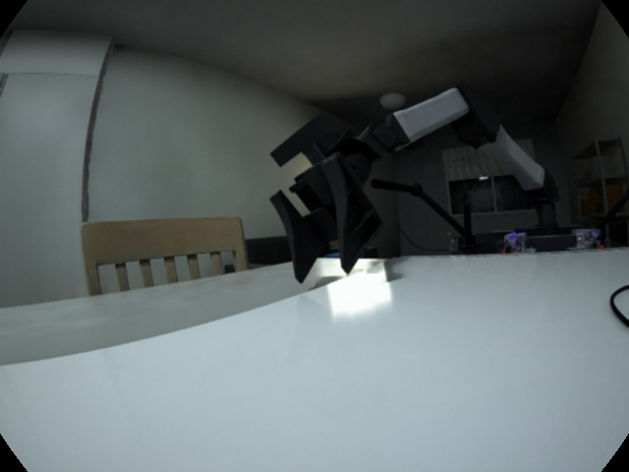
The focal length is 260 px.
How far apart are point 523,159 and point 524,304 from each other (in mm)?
468

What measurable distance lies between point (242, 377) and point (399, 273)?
280 mm

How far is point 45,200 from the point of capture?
3.088ft

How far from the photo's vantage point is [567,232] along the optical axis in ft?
1.36

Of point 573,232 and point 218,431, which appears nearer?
point 218,431

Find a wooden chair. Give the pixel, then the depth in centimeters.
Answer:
(122, 239), 46.1 centimeters

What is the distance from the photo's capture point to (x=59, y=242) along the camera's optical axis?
1.02 meters

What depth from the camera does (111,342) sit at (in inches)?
5.96

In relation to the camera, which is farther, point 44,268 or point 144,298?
point 44,268

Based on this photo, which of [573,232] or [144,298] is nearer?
[144,298]

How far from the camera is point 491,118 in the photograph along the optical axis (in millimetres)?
387

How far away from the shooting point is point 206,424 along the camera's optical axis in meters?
0.08

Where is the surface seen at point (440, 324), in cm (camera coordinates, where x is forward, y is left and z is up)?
(15.8, -8.9, -6.2)

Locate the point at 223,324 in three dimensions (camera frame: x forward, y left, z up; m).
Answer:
(0.197, 0.076, -0.074)

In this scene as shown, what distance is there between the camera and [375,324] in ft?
0.58

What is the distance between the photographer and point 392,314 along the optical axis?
0.636ft

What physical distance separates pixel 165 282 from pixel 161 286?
1.56 metres

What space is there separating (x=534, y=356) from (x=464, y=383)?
1.85 inches
